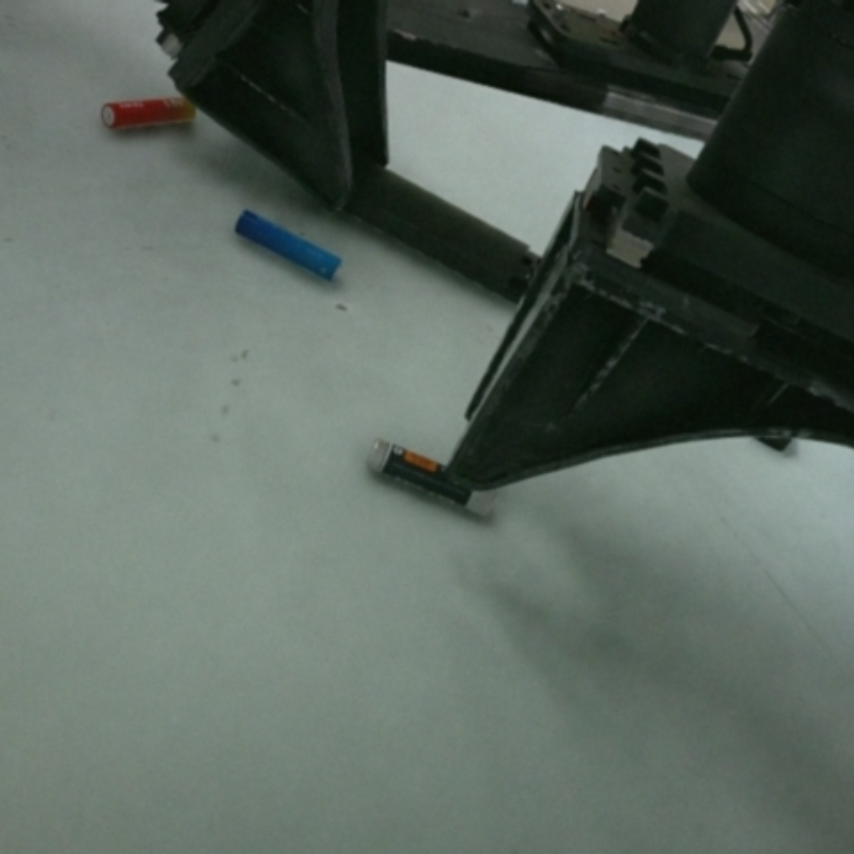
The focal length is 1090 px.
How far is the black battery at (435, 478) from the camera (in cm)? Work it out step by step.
Actual size ≈ 4.3 cm
Opposite edges: (370, 451), (494, 503)
Size in pixels = √((494 − 370)² + (503 − 451)²) = 134 px
Depth = focal length × actual size ÷ size in pixels = 1090 × 4.3 ÷ 134 = 35.0 cm
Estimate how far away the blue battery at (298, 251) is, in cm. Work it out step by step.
Actual size ≈ 4.5 cm
Opposite edges: (238, 220), (341, 273)
Size in pixels = √((341 − 238)² + (273 − 220)²) = 116 px
Depth = focal length × actual size ÷ size in pixels = 1090 × 4.5 ÷ 116 = 42.3 cm
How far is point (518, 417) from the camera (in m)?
0.31
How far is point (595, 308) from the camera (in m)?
0.29
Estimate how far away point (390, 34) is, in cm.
65.6
